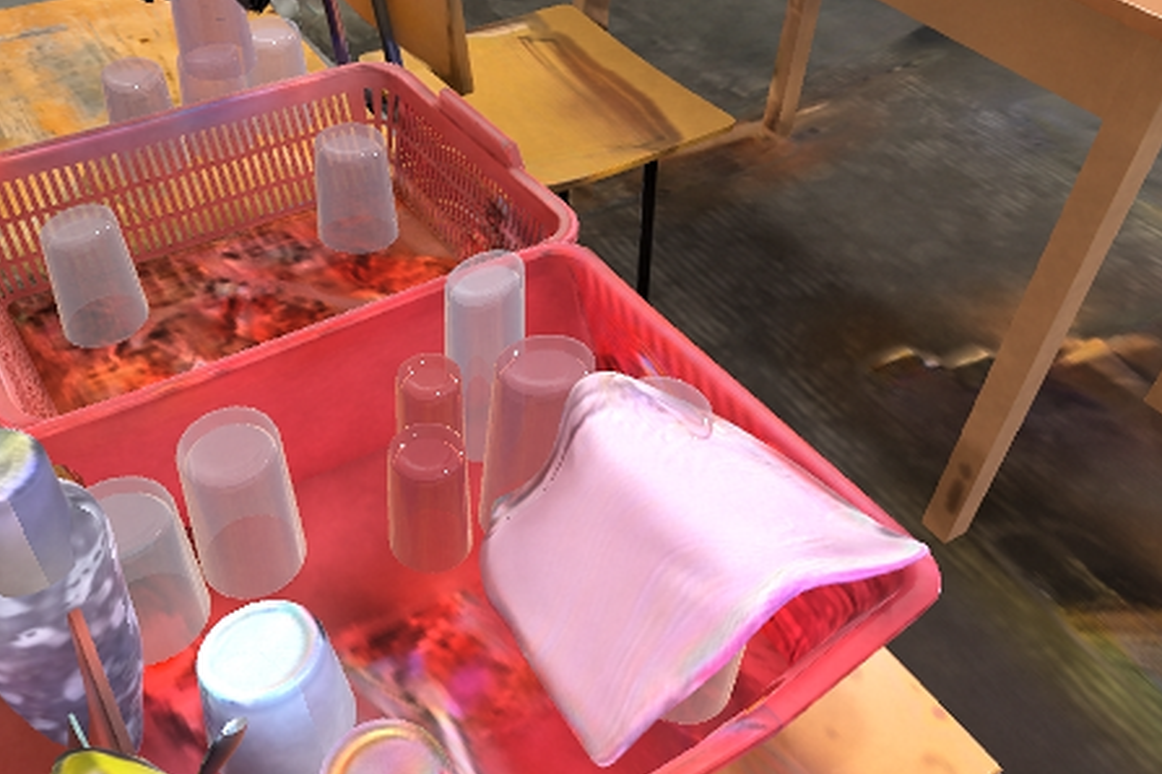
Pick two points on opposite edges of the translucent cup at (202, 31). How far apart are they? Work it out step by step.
Real size ≈ 5.3 cm
Edges: (176, 36), (249, 24)
Size in the image = √((249 − 176)² + (36 − 24)²) = 74 px
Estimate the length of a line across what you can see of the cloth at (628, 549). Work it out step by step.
Real size ≈ 16.7 cm
Edges: (507, 630), (777, 452)
Size in the image = √((777 − 507)² + (630 − 452)²) = 323 px
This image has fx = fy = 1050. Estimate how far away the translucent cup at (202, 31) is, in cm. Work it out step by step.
Depth = focal length × real size / size in the image = 1050 × 5.3 / 74 = 75.2 cm
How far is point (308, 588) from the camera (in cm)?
62.5
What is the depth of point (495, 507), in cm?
58.7
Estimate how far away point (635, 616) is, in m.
0.48
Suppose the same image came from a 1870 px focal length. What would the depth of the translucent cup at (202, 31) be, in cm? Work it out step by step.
Depth = focal length × real size / size in the image = 1870 × 5.3 / 74 = 133.9 cm
